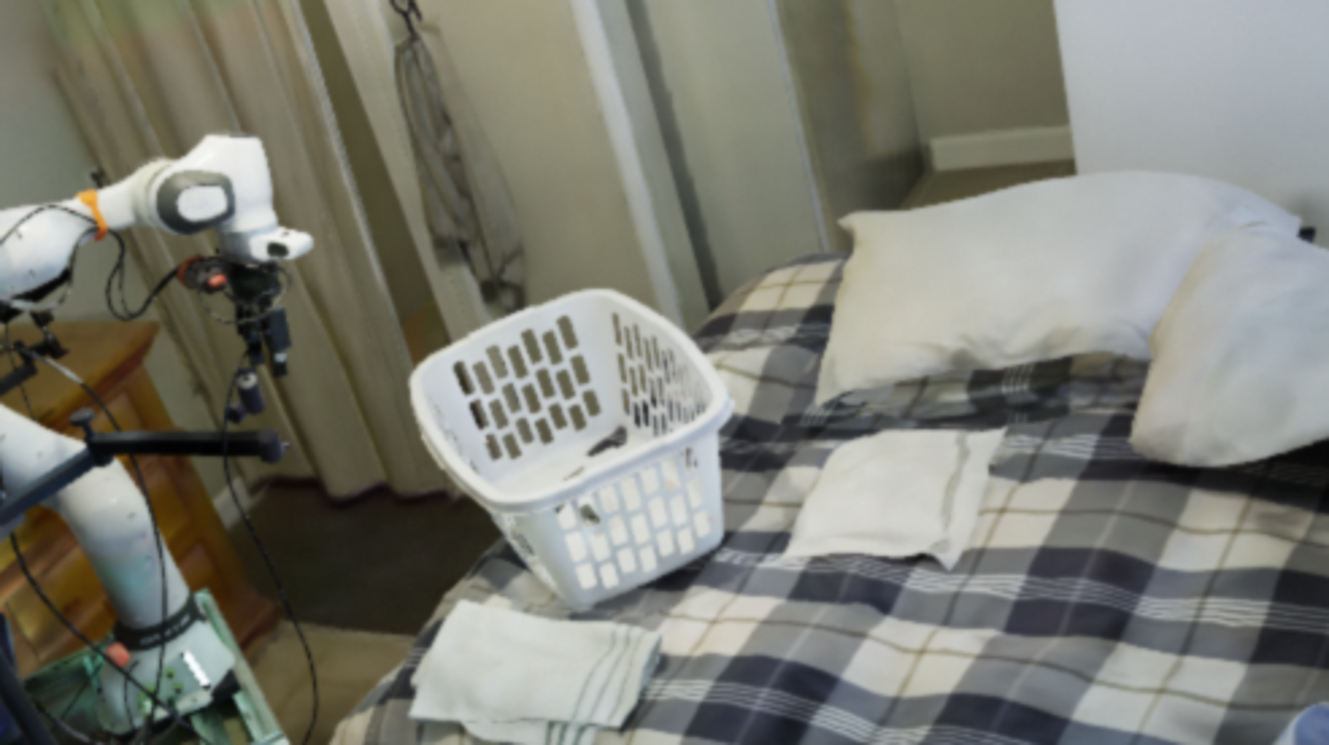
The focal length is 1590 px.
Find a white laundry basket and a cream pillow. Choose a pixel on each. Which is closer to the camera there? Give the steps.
White laundry basket: pixel (619, 525), depth ≈ 255.7 cm
Cream pillow: pixel (1319, 317), depth ≈ 207.9 cm
Depths: 207.9 < 255.7
Closer to the camera: cream pillow
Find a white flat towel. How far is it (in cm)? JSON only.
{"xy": [895, 511], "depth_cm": 234.8}
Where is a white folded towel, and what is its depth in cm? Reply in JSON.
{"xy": [463, 678], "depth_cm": 230.3}
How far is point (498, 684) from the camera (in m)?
2.27
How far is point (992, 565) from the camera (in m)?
2.17
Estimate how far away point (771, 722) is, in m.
2.03
